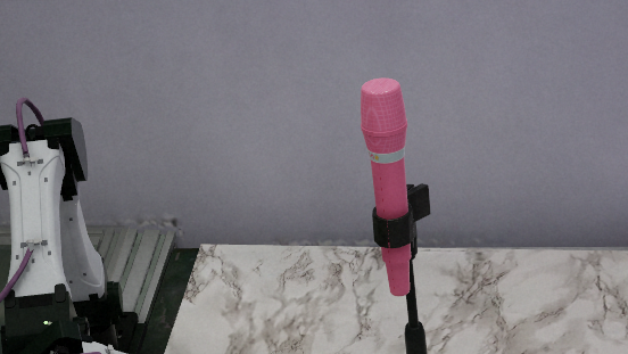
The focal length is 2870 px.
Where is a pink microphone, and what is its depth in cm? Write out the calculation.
Position in the image: (382, 99)
Edge pixels: (383, 78), (385, 218)
Apparent size = sqrt((385 - 383)^2 + (218 - 78)^2) = 140 px
Real size: about 14.9 cm
Depth = focal length * real size / apparent size = 2870 * 14.9 / 140 = 305.4 cm
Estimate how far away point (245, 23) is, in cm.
340.8
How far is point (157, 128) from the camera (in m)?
3.509
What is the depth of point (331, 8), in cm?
338.0
